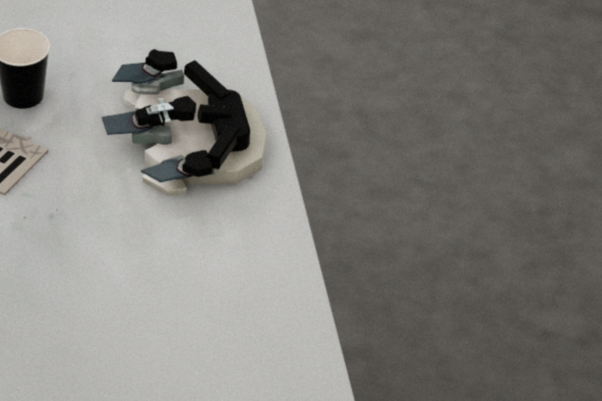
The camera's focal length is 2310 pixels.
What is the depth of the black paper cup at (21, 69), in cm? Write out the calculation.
True size ≈ 12.4 cm
Endpoints: (21, 28), (21, 108)
Size in pixels = 108 − 28 = 80 px
Depth = focal length × true size / size in pixels = 2310 × 12.4 / 80 = 358.1 cm
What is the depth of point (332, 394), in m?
3.094
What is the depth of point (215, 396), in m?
3.094
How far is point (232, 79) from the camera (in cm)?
358.6
